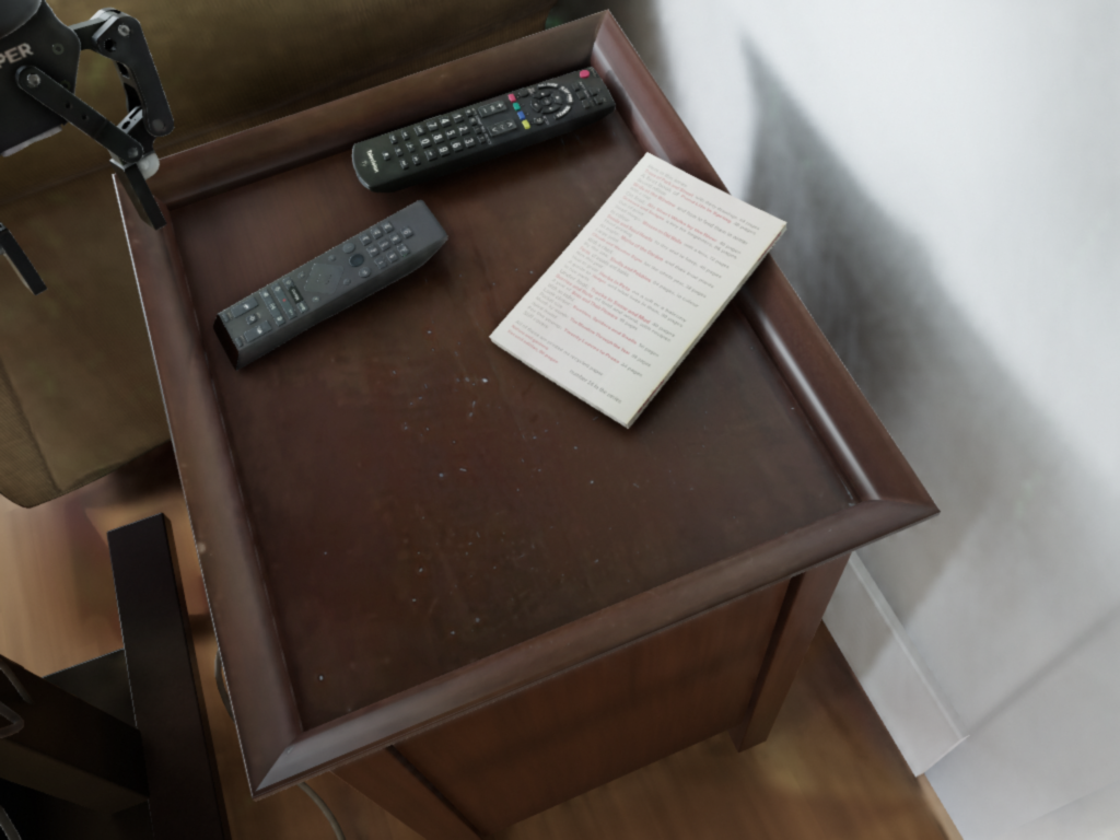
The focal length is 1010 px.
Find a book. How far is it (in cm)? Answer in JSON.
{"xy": [570, 324], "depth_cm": 70.7}
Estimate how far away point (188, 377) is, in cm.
69.9
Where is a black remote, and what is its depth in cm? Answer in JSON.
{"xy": [526, 121], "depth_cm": 79.1}
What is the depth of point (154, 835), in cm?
109.4
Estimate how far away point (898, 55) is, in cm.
67.3
